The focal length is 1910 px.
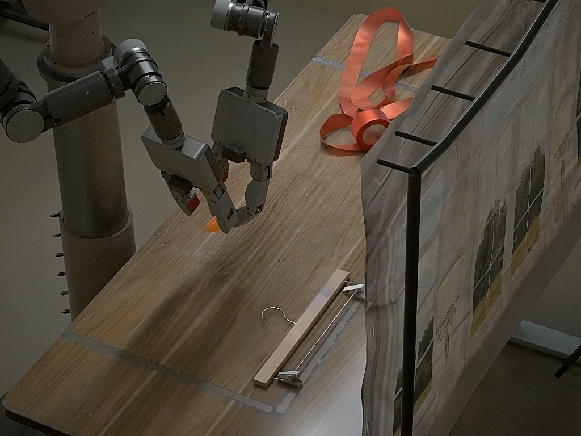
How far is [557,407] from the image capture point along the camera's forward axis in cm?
479.1

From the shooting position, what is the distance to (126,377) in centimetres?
366.7

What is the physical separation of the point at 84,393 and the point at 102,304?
0.817ft

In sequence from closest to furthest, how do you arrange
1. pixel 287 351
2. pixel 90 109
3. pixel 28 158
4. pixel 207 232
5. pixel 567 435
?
1. pixel 90 109
2. pixel 287 351
3. pixel 207 232
4. pixel 567 435
5. pixel 28 158

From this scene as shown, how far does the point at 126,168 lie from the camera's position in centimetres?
555.3

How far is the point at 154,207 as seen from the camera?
5415mm

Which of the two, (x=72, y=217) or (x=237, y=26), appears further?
(x=72, y=217)

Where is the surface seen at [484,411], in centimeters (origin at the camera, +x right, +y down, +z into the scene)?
(48.6, 48.5, 478.4)

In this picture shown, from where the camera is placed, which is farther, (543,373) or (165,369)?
(543,373)

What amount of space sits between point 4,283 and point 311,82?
1244 millimetres

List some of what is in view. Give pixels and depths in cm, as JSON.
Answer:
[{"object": "red orange ribbon", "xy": [353, 100], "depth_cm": 431.9}, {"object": "wooden hanger", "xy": [274, 360], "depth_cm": 367.8}]

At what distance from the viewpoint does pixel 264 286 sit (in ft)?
12.654

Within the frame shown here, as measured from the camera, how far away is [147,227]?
5.350 metres

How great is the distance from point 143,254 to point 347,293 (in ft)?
1.436

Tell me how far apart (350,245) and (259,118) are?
37.9 centimetres

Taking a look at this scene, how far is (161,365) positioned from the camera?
12.105 feet

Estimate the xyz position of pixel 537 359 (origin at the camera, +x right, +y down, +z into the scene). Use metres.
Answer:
(0.636, 0.363, 4.923)

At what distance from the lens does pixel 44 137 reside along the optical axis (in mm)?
5671
